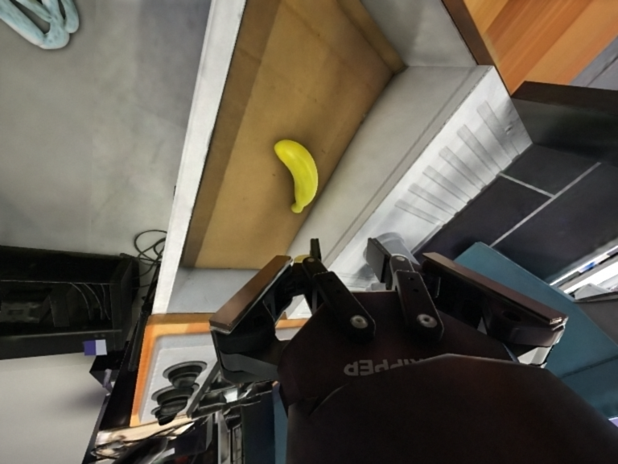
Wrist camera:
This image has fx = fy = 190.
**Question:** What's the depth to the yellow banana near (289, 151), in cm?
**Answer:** I'd estimate 19.4 cm.

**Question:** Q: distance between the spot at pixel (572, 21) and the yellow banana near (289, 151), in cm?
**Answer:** It's about 21.2 cm.

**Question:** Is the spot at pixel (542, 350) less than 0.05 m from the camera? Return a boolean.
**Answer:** False

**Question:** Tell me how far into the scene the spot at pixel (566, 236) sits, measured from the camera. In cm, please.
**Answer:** 16.2 cm from the camera.

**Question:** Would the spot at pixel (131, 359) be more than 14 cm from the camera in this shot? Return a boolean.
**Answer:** True

